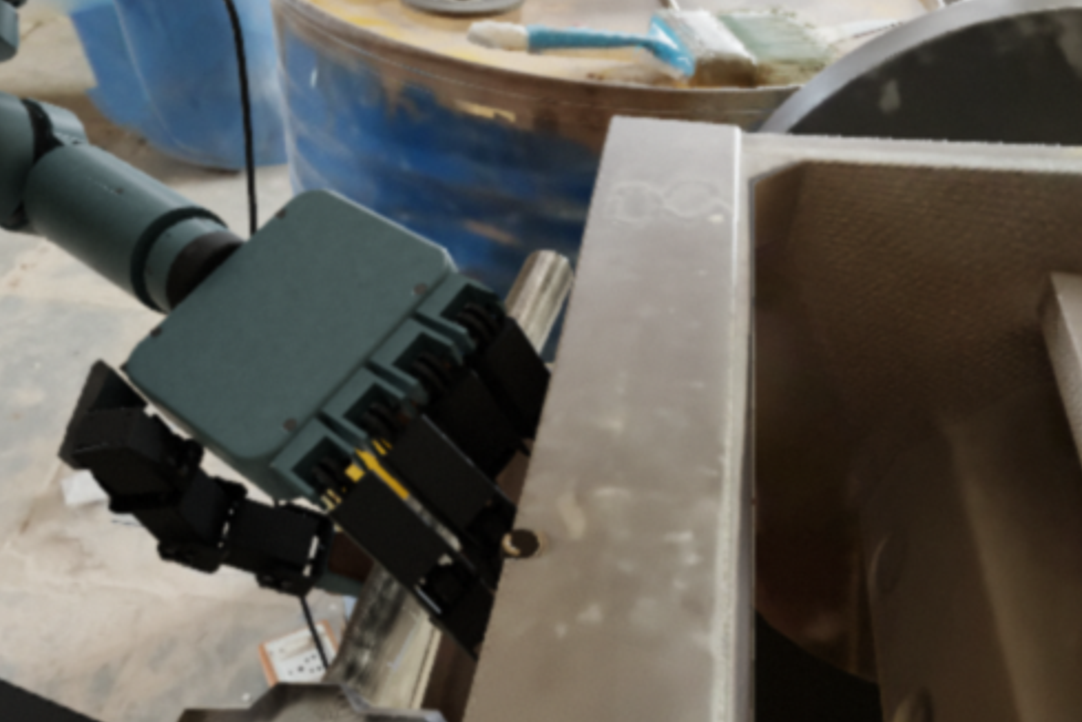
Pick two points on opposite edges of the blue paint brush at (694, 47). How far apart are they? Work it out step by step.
Physical span: about 23.8 cm
Edge pixels: (526, 51), (833, 45)
Apparent span = sqrt((833 - 526)^2 + (51 - 45)^2) = 307 px
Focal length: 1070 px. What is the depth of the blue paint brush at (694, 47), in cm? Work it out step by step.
Depth = focal length * physical span / apparent span = 1070 * 23.8 / 307 = 83.0 cm
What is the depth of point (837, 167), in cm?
51.6
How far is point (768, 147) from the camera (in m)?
0.522
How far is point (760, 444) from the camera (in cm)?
63.2
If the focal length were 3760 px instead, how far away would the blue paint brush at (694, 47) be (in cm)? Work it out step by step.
Depth = focal length * physical span / apparent span = 3760 * 23.8 / 307 = 291.5 cm
